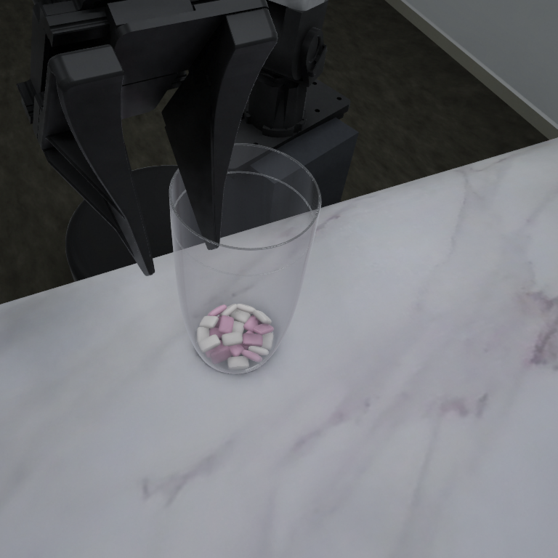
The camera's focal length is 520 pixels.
Q: Compared with the point at (289, 552), is the point at (67, 301) farther from the camera? Return JSON.
A: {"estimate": true}
Q: I want to know how far the point at (289, 552) is from the point at (123, 544). (in cm) Return JSON.
A: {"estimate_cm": 10.2}
Q: How far into the scene is the point at (7, 484), counting from the camera? (in cm) Return JSON.
A: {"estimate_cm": 33.3}
Q: What's the camera's distance to the point at (296, 370)? (in cm) Return JSON.
A: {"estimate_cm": 40.5}
Q: How far back from the lens is the point at (548, 531)? (in cm) Return JSON.
A: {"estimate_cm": 35.0}
Q: From the camera, how far is the point at (447, 163)? (in cm) Return JSON.
A: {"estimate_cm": 175.4}
